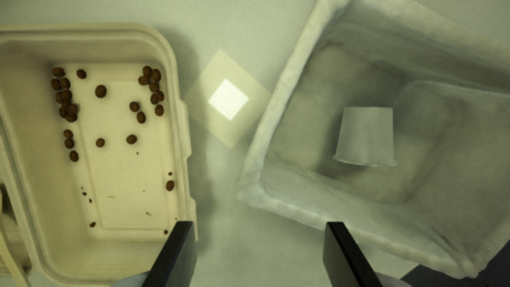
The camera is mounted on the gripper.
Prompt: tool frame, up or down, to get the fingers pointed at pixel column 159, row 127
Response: up

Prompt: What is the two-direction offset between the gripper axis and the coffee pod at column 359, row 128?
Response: right by 7.9 cm, then up by 3.0 cm

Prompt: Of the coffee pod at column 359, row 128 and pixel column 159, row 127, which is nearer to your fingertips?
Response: coffee pod at column 359, row 128

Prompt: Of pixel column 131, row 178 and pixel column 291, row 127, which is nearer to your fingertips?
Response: pixel column 291, row 127

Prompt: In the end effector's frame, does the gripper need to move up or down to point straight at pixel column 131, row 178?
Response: down

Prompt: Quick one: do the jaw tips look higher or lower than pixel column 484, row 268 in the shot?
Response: higher

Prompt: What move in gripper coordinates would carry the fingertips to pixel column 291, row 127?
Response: right by 3.2 cm, then up by 2.3 cm, then forward by 12.3 cm

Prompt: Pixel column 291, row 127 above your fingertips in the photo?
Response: yes

